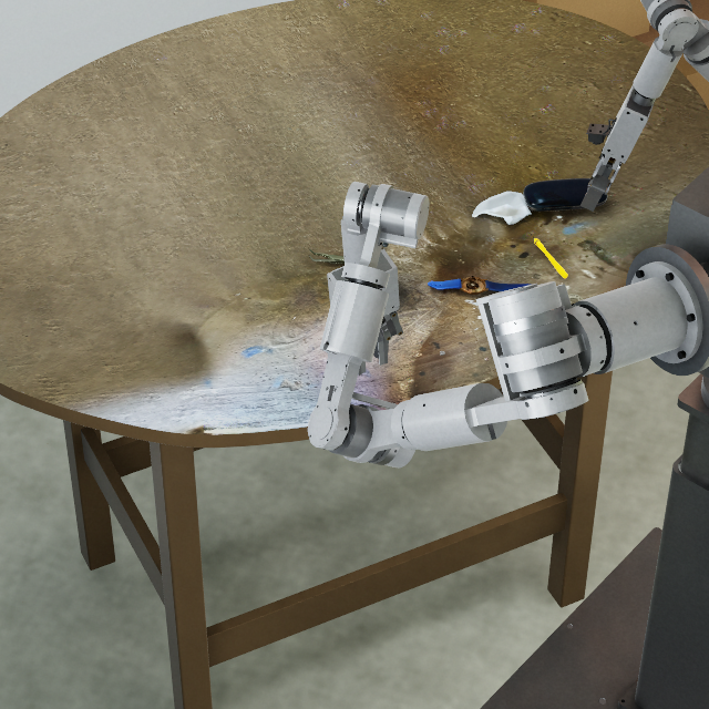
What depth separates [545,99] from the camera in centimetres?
370.2

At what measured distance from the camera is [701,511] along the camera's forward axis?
10.169ft

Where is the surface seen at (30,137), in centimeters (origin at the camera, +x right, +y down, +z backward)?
(-55.4, -37.0, -362.1)

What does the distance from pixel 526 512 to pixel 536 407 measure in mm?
1470

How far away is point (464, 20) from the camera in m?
3.869

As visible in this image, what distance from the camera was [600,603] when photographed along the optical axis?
3.653m

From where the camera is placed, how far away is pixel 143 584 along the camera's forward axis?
423.3 cm

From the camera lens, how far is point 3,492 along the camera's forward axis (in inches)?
173.50

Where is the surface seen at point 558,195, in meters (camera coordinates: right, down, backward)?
(0.335, -0.261, -3.474)

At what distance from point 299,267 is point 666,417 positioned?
1.432 meters

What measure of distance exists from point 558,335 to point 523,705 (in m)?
1.155

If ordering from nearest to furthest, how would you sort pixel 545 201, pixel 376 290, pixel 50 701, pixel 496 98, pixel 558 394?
1. pixel 558 394
2. pixel 376 290
3. pixel 545 201
4. pixel 496 98
5. pixel 50 701

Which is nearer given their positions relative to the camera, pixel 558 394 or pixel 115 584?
pixel 558 394

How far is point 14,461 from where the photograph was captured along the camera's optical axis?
4.470 metres

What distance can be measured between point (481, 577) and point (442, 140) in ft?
3.389

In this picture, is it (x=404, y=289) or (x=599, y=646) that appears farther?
(x=599, y=646)

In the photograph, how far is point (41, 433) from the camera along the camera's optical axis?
4.527 m
